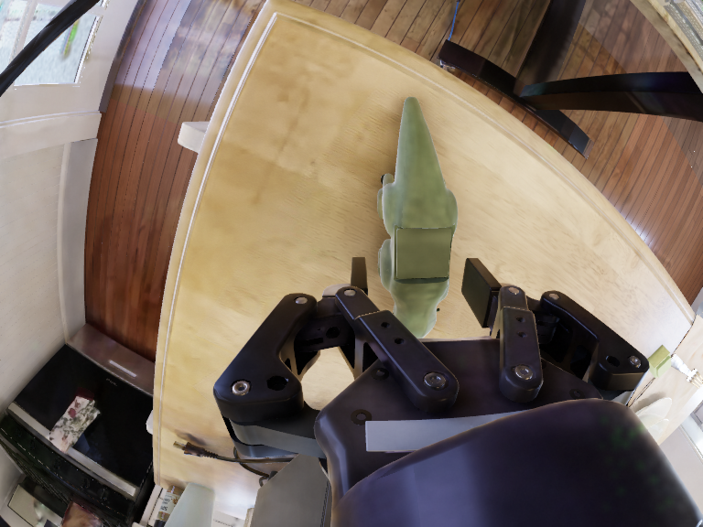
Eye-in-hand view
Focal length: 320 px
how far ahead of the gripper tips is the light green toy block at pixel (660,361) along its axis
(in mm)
About 35mm.
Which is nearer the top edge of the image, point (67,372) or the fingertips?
The fingertips are nearer the top of the image than point (67,372).
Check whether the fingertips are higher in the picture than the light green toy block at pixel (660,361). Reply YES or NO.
YES.
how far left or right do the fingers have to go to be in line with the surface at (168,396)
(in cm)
From here, 25.0cm left.
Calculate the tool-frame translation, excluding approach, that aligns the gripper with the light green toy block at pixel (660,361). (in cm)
Go 36.5cm right and 14.7cm down.
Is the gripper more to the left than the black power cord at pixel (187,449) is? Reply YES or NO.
NO.
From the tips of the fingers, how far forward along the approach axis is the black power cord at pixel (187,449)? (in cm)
It's 4.3cm.
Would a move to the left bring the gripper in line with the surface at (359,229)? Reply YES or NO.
YES.
